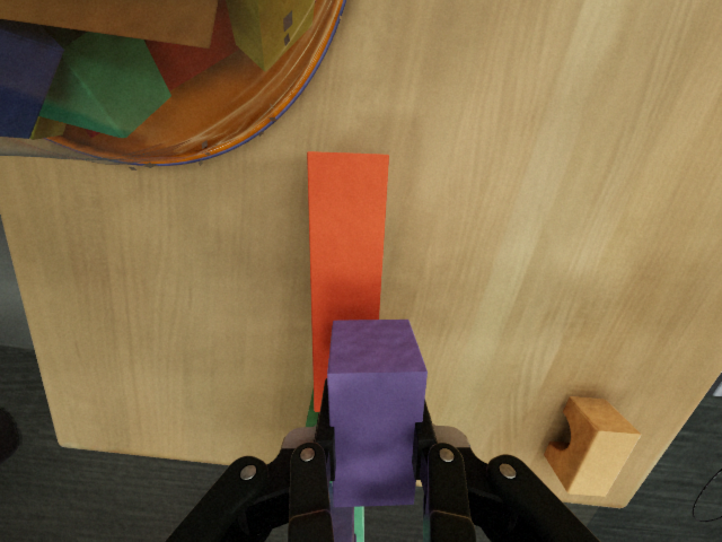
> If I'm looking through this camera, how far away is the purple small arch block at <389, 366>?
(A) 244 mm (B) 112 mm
(B)
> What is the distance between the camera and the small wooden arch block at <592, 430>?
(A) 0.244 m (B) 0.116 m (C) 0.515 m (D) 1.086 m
(A)
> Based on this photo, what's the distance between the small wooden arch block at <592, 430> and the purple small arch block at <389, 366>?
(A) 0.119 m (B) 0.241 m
(B)
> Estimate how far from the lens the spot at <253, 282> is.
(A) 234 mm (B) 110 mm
(A)
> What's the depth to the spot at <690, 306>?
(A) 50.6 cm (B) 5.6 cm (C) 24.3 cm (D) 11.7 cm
(C)
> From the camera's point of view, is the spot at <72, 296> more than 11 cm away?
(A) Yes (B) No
(A)
